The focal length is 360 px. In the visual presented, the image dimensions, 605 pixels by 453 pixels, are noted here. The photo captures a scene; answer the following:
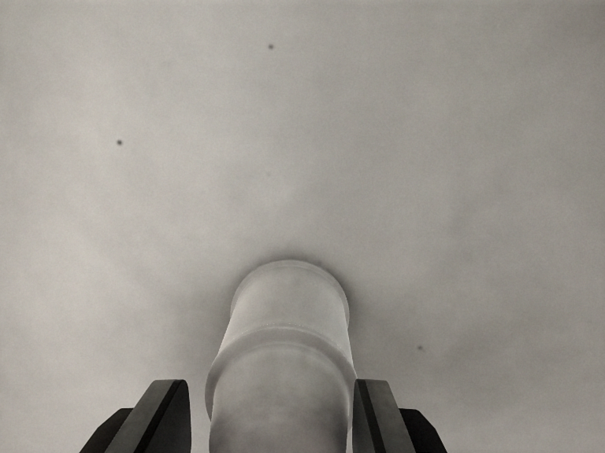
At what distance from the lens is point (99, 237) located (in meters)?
0.14

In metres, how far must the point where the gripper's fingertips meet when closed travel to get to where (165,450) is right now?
0.02

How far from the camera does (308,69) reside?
0.12m

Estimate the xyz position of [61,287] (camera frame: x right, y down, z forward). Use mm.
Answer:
(-94, 24, 138)

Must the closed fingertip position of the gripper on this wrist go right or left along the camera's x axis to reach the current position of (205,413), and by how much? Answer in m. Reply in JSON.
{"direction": "left", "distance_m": 0.033}

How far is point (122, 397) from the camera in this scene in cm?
14.8

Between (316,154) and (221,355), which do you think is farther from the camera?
(316,154)

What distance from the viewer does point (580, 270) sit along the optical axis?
0.14 meters

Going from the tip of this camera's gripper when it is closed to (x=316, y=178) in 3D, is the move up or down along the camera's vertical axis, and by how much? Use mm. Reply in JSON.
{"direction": "up", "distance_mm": 60}

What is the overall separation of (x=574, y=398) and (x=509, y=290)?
5.7cm

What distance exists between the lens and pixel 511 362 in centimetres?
14.3

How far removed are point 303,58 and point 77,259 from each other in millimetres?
112

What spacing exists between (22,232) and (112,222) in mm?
35

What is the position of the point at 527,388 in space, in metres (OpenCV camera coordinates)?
(0.092, 0.066, 0.146)

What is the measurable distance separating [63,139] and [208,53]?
0.06 meters

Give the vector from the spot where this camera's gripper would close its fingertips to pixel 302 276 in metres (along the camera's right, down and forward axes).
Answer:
(0.007, -0.026, 0.042)

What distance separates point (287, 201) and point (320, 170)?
1.7 centimetres

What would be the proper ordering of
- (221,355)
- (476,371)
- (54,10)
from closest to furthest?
(221,355) → (54,10) → (476,371)

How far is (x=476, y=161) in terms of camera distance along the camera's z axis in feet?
0.42

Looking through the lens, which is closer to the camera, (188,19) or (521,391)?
(188,19)

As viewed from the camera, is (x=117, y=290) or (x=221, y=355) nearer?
(x=221, y=355)

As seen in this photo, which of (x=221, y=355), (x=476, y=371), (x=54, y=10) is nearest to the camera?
(x=221, y=355)

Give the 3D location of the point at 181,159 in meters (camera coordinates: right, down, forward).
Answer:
(-0.044, -0.024, 0.129)

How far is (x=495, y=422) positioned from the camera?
0.488 ft

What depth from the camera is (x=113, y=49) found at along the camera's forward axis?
0.401 ft

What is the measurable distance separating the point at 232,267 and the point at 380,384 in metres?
0.08

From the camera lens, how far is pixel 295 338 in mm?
86
